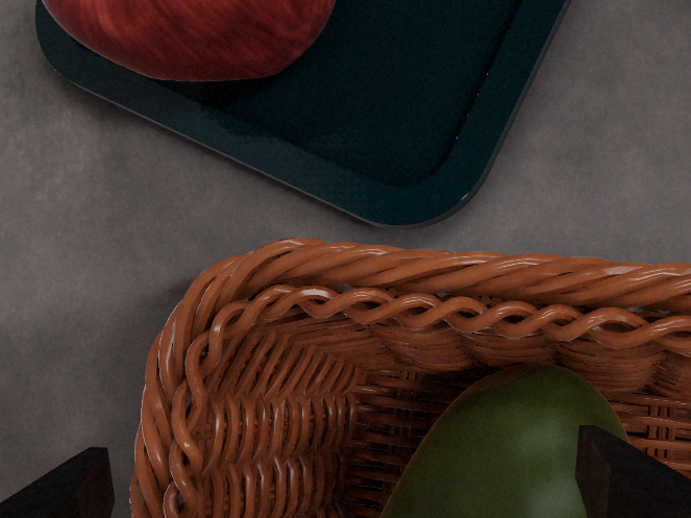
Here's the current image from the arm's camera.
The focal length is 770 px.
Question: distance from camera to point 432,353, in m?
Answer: 0.198 m

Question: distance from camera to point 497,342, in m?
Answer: 0.177 m

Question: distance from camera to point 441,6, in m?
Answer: 0.232 m

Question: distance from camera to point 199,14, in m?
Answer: 0.185 m

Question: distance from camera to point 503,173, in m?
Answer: 0.226 m

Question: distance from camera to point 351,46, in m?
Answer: 0.239 m

